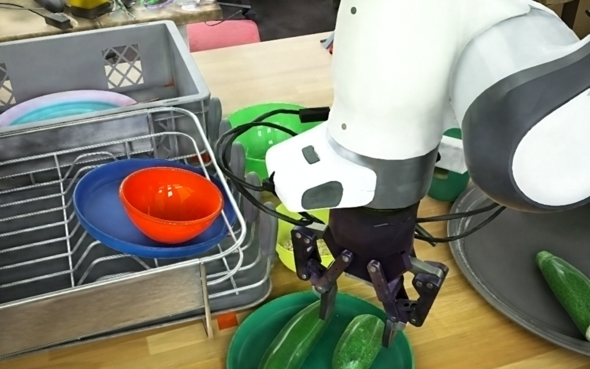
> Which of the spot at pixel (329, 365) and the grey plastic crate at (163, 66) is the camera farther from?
the grey plastic crate at (163, 66)
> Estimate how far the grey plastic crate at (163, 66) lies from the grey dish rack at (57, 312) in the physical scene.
around 63.5 cm
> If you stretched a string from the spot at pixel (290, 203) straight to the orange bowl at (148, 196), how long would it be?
around 32.1 cm
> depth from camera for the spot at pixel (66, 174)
around 89.1 cm
